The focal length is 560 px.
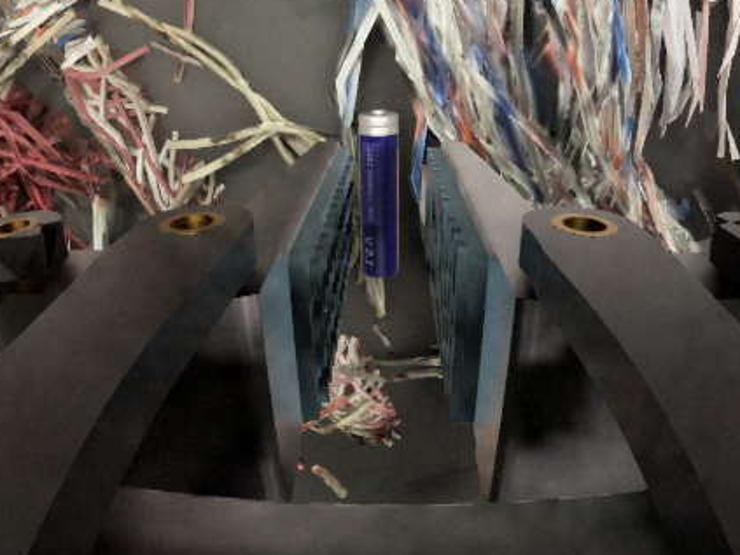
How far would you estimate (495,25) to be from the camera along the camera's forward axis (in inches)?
4.10

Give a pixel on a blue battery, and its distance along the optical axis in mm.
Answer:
(376, 195), 141 mm

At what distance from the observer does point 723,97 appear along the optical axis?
121 mm

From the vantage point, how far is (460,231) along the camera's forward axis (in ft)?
0.209

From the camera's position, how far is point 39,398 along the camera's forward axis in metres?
0.024

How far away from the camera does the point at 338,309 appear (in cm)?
8.5

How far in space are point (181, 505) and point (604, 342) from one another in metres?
0.024

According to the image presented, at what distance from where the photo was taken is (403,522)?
0.078ft

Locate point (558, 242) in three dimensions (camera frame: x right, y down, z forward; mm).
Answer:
(15, -3, 42)

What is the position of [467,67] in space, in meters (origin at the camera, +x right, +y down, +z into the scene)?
(0.021, -0.045, 0.112)

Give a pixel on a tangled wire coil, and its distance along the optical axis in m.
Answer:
(557, 62), 0.101 m

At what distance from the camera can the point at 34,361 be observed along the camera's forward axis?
0.026m

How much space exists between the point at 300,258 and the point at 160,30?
0.359 feet

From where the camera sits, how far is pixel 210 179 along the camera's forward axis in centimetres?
14.9

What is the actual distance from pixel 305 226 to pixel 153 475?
33mm

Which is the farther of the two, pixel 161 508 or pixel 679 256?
pixel 679 256

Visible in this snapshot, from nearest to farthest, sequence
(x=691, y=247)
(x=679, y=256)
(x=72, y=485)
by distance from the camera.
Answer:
1. (x=72, y=485)
2. (x=679, y=256)
3. (x=691, y=247)

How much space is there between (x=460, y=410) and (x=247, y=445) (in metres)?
0.026

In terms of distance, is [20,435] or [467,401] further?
[467,401]
